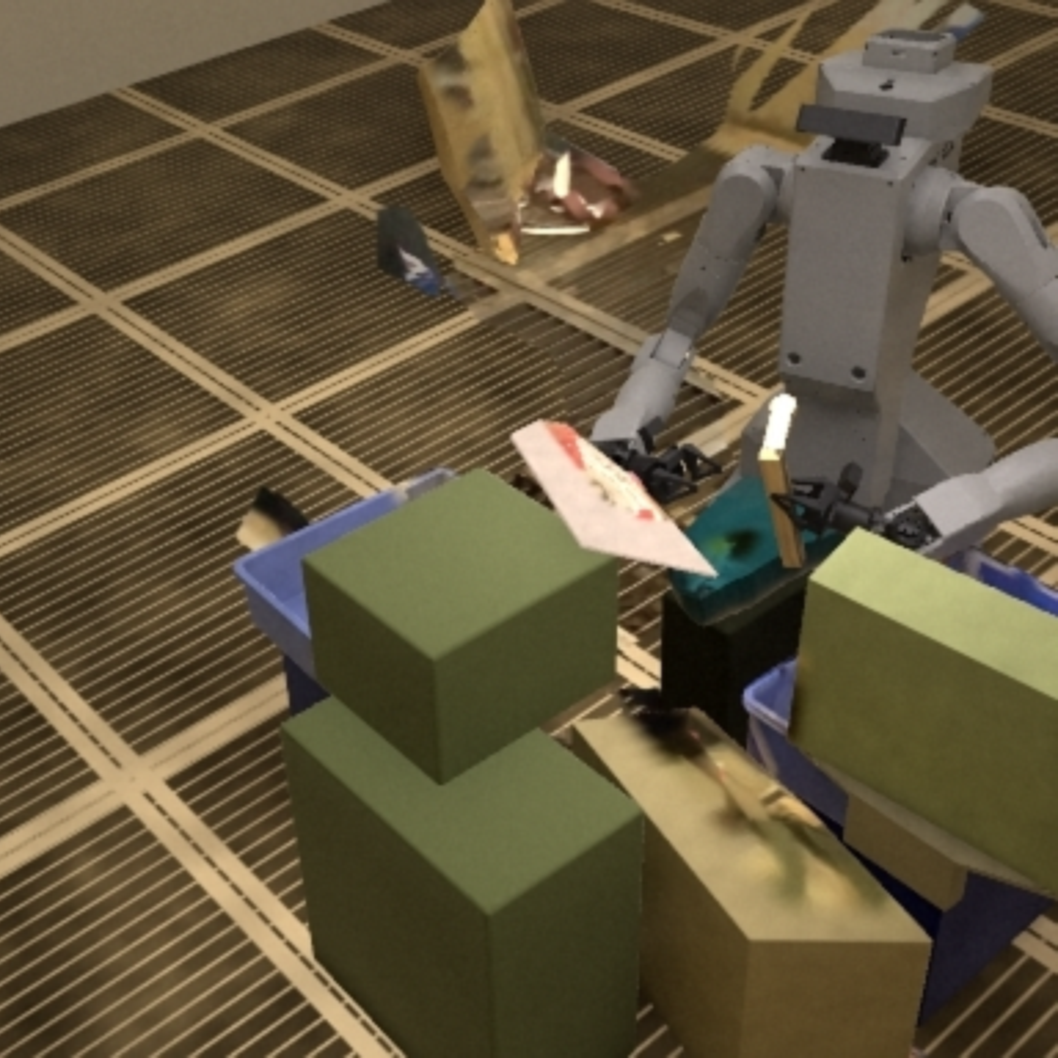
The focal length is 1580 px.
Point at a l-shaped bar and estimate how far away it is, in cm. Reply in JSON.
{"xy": [778, 478], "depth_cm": 257.8}
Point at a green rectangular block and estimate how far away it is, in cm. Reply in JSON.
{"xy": [885, 643], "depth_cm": 216.0}
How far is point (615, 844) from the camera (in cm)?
224.1
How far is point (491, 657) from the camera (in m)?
2.243
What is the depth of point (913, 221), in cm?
270.9
